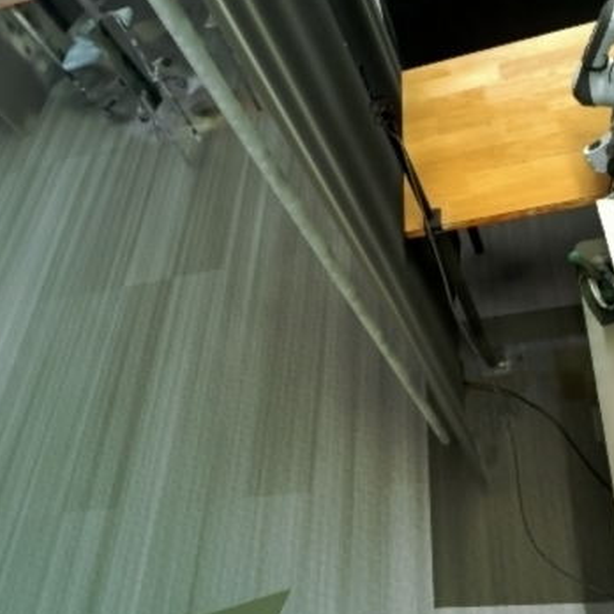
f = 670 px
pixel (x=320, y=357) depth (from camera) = 8.3 feet.
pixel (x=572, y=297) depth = 7.3 feet.
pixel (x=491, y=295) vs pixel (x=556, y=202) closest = Pixel (x=556, y=202).
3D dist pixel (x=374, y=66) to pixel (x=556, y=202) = 1.9 feet.
